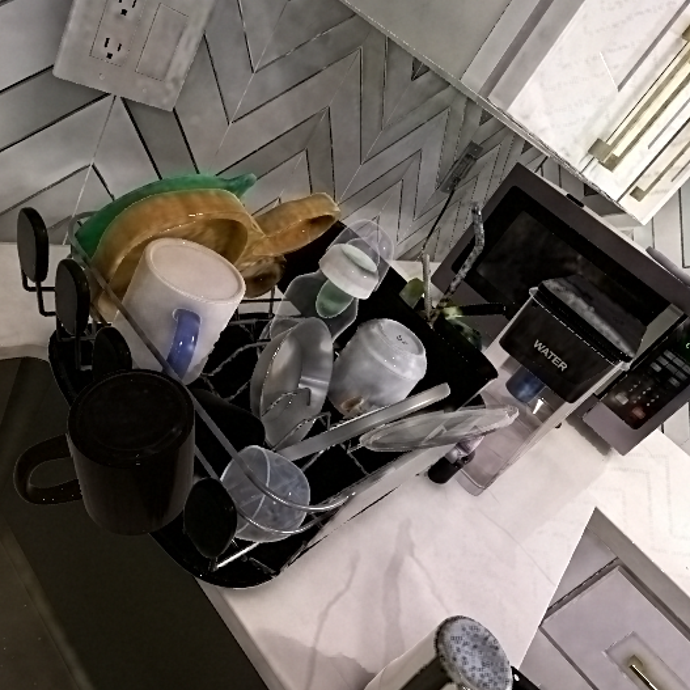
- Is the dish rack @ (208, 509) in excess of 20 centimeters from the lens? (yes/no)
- yes
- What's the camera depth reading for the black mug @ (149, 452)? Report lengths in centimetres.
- 28.3 centimeters
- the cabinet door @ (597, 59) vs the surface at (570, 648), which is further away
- the surface at (570, 648)
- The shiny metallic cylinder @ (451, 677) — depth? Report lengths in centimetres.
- 32.1 centimeters
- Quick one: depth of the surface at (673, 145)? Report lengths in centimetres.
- 86.1 centimeters
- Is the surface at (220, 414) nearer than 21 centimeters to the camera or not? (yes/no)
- no
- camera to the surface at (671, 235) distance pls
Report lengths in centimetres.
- 132.1 centimeters
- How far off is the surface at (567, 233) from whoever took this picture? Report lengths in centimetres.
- 101.8 centimeters
